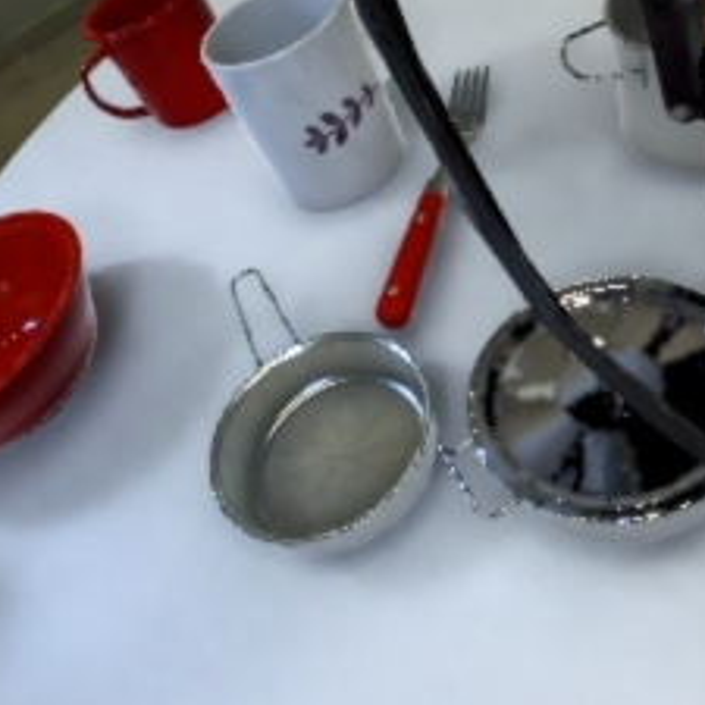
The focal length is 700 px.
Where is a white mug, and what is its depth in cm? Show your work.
Pixel: (302, 98)
Opposite edges: (245, 128), (375, 62)
Size in the image = sqrt((375 - 245)^2 + (128 - 62)^2) = 146 px
Actual size: about 7.8 cm
Distance from the camera = focal length * actual size / size in the image = 700 * 7.8 / 146 = 37.4 cm
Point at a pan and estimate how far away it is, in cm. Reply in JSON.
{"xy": [327, 459], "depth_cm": 30.8}
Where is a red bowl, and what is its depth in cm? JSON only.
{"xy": [20, 305], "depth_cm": 43.2}
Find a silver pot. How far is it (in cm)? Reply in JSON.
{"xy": [628, 531], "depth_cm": 23.0}
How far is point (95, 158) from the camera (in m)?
0.54
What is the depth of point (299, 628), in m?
0.27
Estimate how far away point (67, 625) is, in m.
0.30
